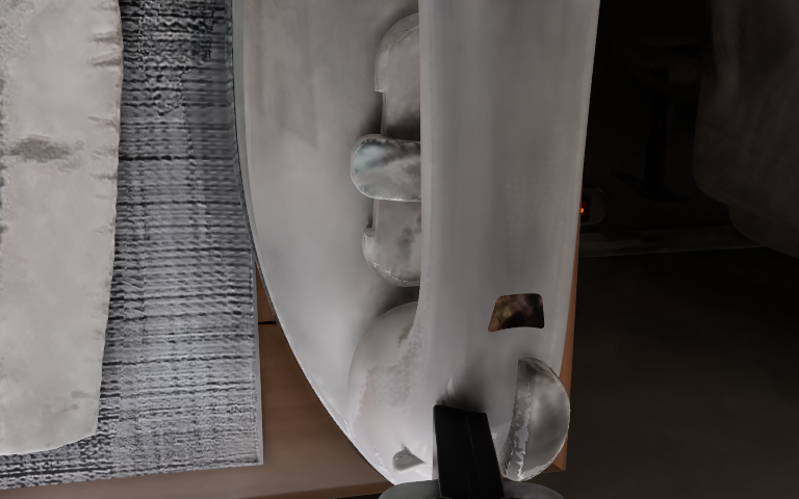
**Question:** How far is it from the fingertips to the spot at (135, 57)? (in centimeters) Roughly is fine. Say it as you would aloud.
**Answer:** sixteen centimetres

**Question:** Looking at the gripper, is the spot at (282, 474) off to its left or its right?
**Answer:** left

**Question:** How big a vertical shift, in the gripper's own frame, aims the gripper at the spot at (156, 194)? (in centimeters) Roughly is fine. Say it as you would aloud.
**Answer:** three centimetres up

